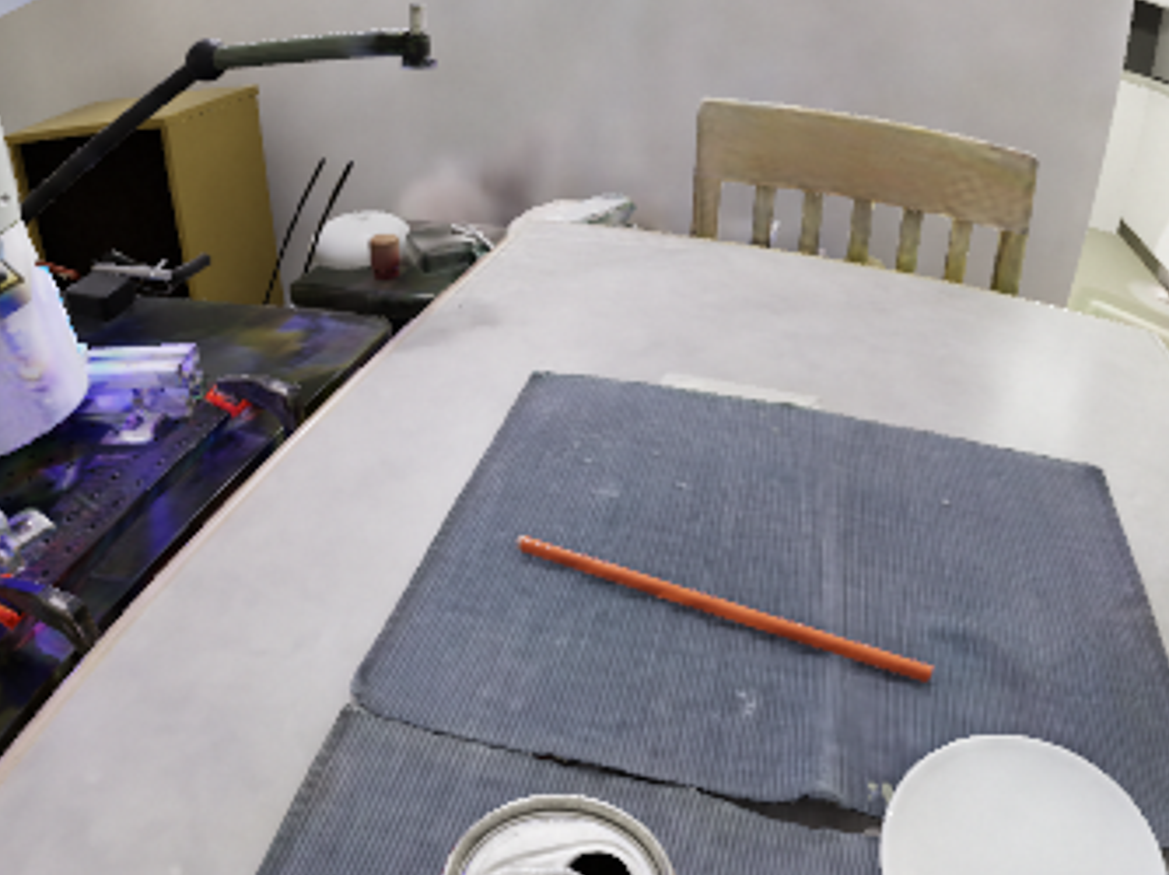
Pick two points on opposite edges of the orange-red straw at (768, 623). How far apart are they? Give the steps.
Real size: about 22.7 cm
Edges: (518, 543), (930, 675)
Apparent size = sqrt((930 - 518)^2 + (675 - 543)^2) = 433 px
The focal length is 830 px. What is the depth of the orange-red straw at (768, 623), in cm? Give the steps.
Distance = focal length * real size / apparent size = 830 * 22.7 / 433 = 43.5 cm
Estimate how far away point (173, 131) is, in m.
1.560
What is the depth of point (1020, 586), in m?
0.433
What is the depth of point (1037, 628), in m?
0.406
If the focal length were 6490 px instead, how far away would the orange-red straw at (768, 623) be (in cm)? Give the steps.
Distance = focal length * real size / apparent size = 6490 * 22.7 / 433 = 340.2 cm
